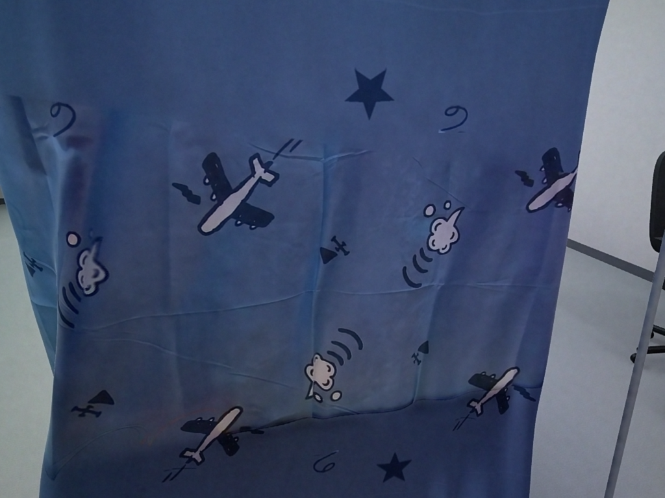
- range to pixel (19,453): 1.90 metres
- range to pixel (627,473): 1.81 metres
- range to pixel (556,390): 2.31 metres
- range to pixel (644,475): 1.80 metres
